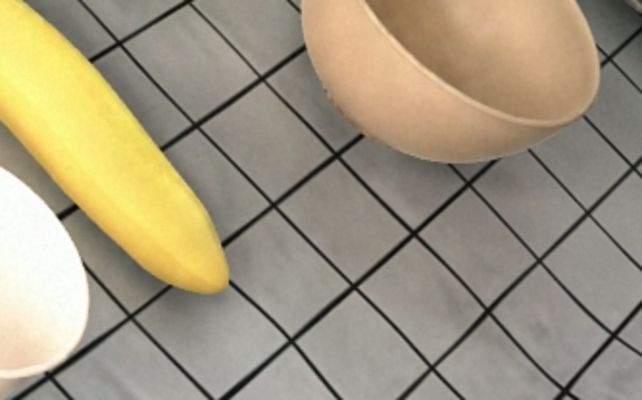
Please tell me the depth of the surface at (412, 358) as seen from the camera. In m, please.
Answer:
0.871
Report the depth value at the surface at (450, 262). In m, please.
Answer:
0.917
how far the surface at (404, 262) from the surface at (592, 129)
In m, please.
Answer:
0.159
